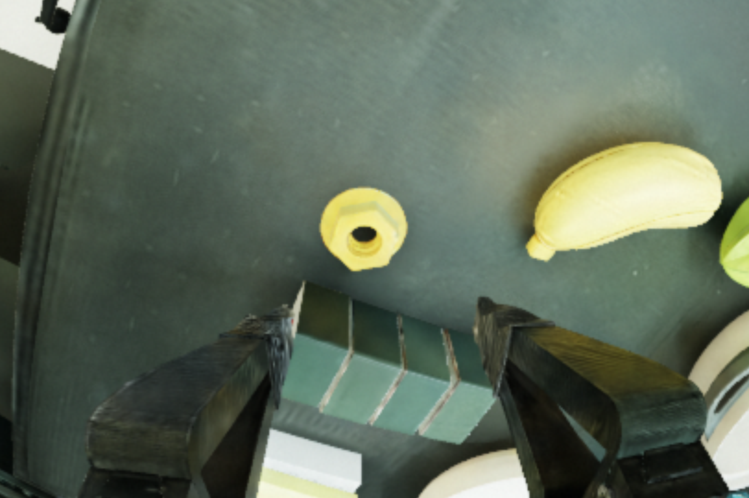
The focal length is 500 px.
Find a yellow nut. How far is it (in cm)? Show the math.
Pixel: (392, 214)
Endpoints: (321, 229), (405, 229)
Size in pixels = 405 − 321 = 84 px
Physical size ≈ 3.4 cm
Distance = focal length × physical size ÷ size in pixels = 500 × 3.4 ÷ 84 = 20.2 cm
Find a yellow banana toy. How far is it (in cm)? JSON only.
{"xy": [585, 198], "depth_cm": 16.0}
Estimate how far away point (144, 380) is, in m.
0.089
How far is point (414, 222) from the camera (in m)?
0.196
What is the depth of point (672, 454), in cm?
6.8
